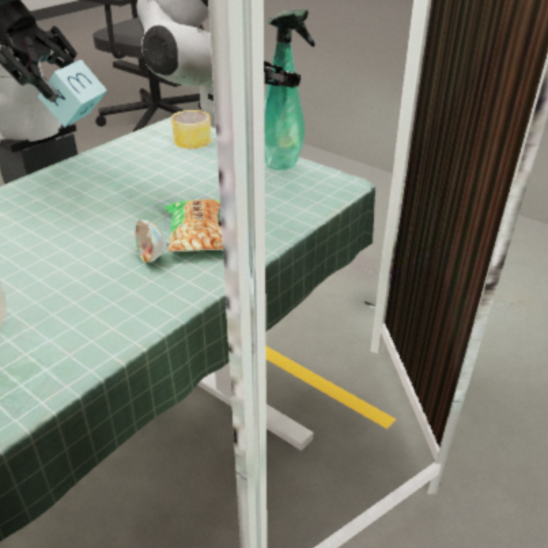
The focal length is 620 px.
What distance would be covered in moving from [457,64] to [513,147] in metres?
0.29

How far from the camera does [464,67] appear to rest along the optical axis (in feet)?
4.15

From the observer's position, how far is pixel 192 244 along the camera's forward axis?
1.07 m

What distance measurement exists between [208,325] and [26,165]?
0.74 meters

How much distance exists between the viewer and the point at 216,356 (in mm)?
1035

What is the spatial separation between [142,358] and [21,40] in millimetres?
580

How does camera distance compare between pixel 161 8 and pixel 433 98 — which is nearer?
pixel 161 8

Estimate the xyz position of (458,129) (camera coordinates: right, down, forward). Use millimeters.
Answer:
(379, -291, 1306)

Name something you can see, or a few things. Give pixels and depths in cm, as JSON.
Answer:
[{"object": "blue numbered cube", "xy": [76, 90], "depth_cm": 106.2}, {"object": "tape roll", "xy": [186, 127], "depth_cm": 141.9}]

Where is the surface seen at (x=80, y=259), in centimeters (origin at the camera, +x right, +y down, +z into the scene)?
(-33.3, -2.3, 107.9)

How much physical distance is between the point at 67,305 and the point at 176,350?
18.9 centimetres

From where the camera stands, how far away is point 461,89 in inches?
50.44

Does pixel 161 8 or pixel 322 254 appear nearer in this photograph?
pixel 161 8

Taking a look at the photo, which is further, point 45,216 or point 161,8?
point 45,216

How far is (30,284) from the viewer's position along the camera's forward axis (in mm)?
1016

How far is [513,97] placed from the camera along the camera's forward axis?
108.3 cm

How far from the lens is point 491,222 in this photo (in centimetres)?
118.6

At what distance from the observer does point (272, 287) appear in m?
1.10
